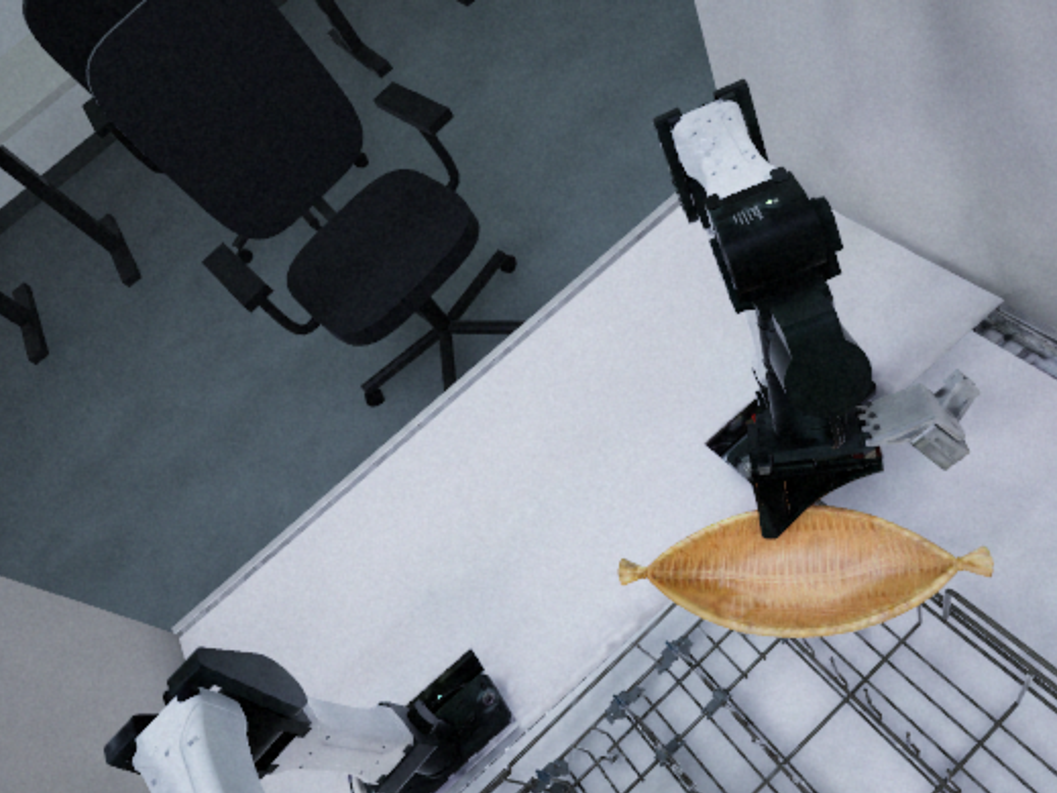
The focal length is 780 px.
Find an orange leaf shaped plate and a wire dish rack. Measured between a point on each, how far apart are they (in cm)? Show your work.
Orange leaf shaped plate: at (815, 563), depth ≈ 66.7 cm
Wire dish rack: at (724, 696), depth ≈ 82.6 cm
Gap in the image plane ≈ 17.9 cm
Depth gap = 82.6 - 66.7 = 15.9 cm
Distance = √(gap in the image plane² + depth gap²) = √(17.9² + 15.9²) = 23.9 cm
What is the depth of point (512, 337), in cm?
127.3
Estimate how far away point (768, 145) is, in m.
1.173
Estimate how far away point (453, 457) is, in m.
1.189
